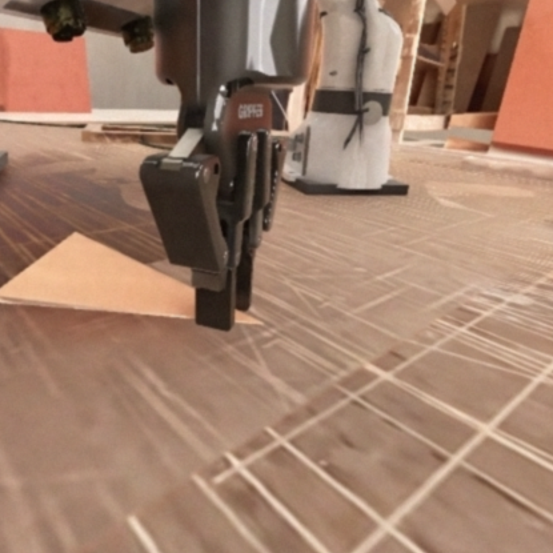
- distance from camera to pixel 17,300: 0.24 metres.
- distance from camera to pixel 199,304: 0.24 metres.
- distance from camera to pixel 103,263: 0.30 metres.
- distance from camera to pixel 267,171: 0.24 metres.
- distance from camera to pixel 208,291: 0.24 metres.
